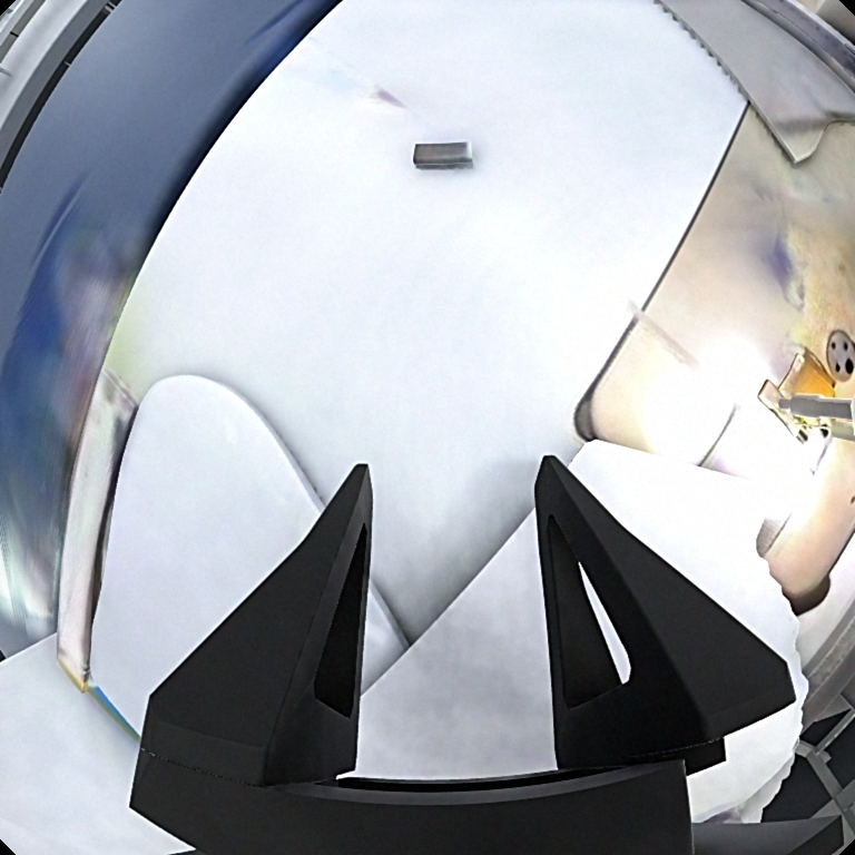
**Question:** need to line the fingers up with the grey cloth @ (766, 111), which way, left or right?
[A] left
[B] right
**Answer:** B

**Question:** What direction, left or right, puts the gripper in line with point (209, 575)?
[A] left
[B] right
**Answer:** A

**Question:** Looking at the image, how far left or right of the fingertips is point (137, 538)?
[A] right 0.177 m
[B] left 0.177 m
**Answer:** B

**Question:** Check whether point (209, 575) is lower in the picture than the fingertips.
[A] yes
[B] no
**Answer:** A

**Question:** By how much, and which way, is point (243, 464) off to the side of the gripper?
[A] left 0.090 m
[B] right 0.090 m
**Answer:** A

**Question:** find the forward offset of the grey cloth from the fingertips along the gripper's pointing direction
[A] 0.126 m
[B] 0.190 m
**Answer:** A

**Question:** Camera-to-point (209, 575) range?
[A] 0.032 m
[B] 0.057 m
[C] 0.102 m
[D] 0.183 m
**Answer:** D

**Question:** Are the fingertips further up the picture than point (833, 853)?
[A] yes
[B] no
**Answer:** A

